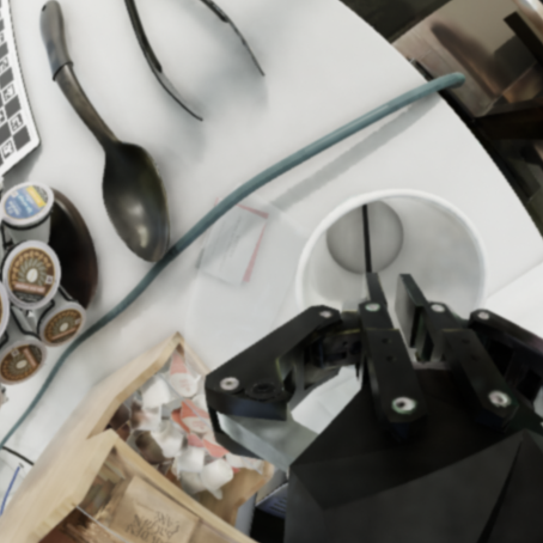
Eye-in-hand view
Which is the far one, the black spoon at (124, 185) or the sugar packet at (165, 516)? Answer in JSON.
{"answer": "black spoon"}
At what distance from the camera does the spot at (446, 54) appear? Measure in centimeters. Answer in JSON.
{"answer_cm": 84.5}
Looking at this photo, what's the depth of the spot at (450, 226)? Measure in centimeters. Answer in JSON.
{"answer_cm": 13.7}
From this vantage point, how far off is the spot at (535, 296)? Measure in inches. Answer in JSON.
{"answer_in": 9.2}
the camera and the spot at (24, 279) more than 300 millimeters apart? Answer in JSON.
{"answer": false}
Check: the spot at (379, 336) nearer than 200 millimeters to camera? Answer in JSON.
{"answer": true}
